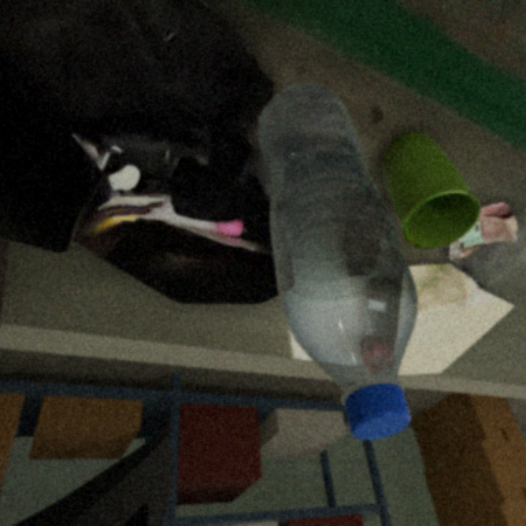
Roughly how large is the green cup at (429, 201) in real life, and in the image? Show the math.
Physical size ≈ 11.5 cm
Edge pixels: (389, 144), (457, 240)
Size in the image = √((457 − 389)² + (240 − 144)²) = 118 px
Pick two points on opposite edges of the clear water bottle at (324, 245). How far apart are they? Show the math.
Physical size ≈ 7.8 cm
Edge pixels: (274, 264), (392, 222)
Size in the image = √((392 − 274)² + (264 − 222)²) = 125 px
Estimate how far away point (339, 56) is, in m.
0.366
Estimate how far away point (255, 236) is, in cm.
49.2
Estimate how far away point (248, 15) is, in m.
0.330
